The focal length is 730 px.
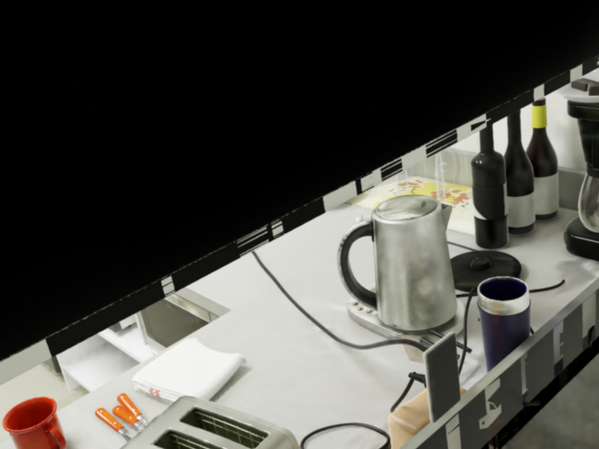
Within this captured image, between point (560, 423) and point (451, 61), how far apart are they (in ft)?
5.22

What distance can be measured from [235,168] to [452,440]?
0.62 meters

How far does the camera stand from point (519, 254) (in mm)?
1623

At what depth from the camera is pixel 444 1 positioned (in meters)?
0.83

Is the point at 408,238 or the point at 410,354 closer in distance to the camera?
the point at 410,354

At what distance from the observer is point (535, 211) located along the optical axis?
5.726 feet

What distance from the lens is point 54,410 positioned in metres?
1.23

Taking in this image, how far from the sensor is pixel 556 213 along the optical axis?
175.0 centimetres

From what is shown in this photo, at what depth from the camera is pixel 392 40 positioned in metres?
0.78

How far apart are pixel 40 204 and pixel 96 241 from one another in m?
0.06

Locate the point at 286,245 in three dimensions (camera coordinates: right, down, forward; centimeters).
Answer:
(-3.3, 5.3, 185.5)

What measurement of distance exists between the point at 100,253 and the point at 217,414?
1.501 ft

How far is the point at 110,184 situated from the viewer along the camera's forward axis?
595mm

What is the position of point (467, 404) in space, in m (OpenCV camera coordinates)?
(0.244, 0.262, 1.052)

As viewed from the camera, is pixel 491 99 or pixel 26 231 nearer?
pixel 26 231

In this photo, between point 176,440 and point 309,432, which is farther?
point 309,432

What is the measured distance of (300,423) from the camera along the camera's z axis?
1224mm

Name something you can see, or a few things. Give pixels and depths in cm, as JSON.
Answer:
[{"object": "red mug", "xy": [47, 435], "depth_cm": 122.2}, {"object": "small white cloth", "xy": [198, 363], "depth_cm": 138.3}, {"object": "blue tumbler", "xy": [499, 330], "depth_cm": 115.5}, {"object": "wine bottle", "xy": [490, 208], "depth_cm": 161.4}, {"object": "silver kettle", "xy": [422, 291], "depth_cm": 132.8}]
